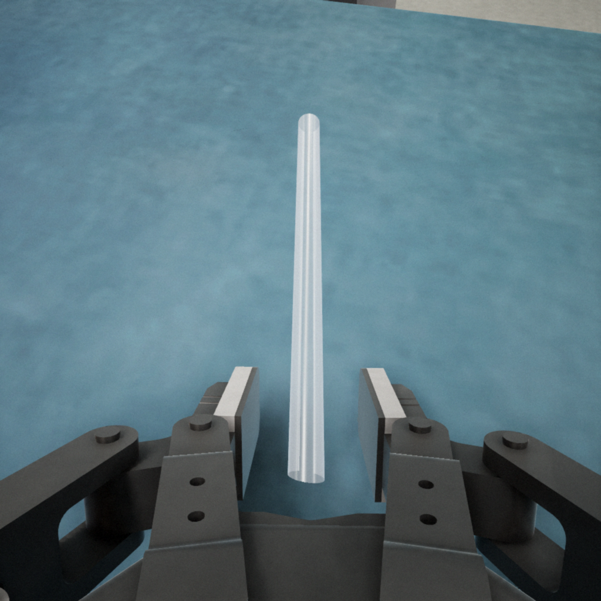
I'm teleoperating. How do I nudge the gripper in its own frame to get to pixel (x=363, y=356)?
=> Right: 1.9 centimetres, up: 0.4 centimetres and forward: 3.3 centimetres
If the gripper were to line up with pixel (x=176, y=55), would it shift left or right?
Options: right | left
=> left
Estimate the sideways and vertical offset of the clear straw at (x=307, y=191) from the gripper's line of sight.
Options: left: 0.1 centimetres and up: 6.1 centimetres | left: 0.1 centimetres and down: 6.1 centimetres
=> left: 0.1 centimetres and up: 6.1 centimetres
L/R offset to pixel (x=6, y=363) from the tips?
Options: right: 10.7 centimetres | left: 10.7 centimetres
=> left: 10.7 centimetres
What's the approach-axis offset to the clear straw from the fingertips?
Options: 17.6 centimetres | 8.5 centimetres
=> 8.5 centimetres
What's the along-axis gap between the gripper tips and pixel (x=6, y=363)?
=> 3.1 centimetres
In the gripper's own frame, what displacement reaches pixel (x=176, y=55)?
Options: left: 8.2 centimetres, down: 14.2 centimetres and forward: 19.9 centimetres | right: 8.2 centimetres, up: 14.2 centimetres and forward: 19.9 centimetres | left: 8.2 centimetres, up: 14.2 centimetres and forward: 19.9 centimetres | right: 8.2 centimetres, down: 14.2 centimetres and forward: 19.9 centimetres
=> left: 8.2 centimetres, up: 14.2 centimetres and forward: 19.9 centimetres
